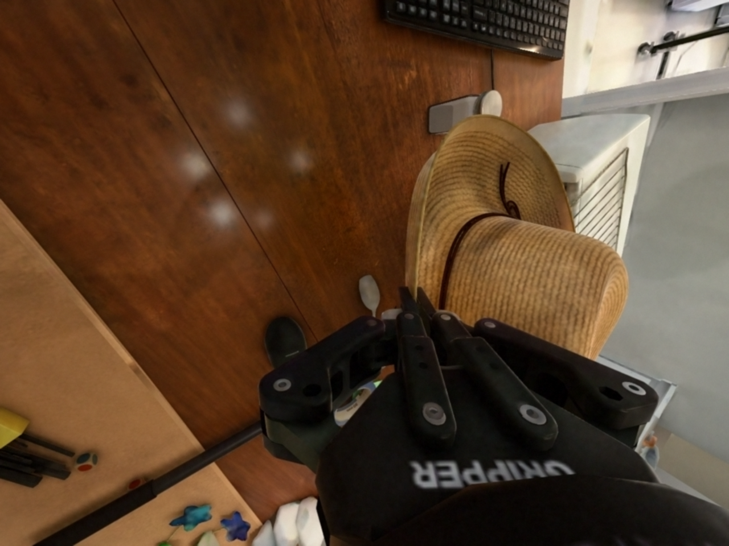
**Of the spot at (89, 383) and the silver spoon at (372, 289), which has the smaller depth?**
The spot at (89, 383).

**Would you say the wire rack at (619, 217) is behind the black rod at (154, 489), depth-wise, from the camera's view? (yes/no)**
Yes.

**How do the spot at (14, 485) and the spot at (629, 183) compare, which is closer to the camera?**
The spot at (14, 485).

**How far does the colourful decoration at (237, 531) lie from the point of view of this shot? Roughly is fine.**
45 cm.

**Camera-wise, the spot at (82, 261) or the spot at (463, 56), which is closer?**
The spot at (82, 261).

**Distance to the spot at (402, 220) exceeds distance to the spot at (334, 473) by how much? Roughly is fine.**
42 cm.

